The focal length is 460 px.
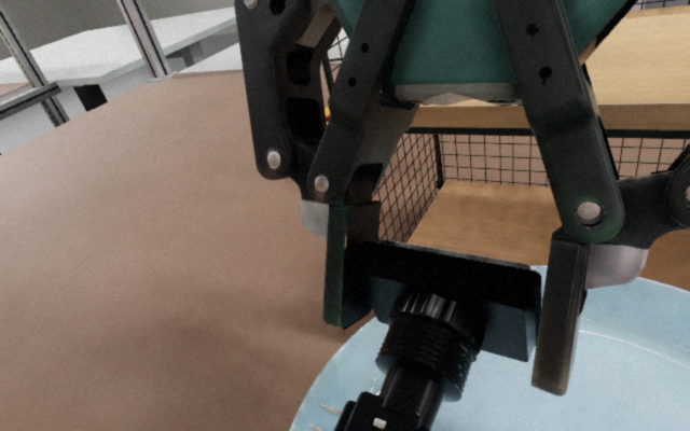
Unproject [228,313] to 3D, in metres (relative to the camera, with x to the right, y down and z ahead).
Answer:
(-0.099, 0.082, 0.385)

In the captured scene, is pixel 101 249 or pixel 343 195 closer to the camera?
pixel 343 195

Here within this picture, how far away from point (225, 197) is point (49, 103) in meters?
1.359

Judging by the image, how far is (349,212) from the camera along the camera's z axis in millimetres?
132

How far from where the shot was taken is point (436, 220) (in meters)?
0.392

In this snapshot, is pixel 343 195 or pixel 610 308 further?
pixel 610 308

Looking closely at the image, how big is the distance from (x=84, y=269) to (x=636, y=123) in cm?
51.3

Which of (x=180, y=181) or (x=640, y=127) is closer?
(x=640, y=127)

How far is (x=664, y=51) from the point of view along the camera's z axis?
9.07 inches

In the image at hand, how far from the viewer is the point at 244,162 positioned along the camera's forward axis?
63.8 centimetres

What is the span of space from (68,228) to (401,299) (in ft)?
1.921

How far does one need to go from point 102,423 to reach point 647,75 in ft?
1.273

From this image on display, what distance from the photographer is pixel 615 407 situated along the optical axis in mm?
165

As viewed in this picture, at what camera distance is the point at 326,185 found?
12.9 centimetres

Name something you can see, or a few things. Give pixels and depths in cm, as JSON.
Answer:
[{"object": "black wire shelf", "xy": [524, 225], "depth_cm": 36.0}]

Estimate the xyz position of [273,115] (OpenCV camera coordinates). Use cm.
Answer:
(-2.1, -3.0, 13.6)

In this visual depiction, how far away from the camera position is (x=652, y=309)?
0.601ft

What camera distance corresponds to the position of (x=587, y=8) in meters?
0.093
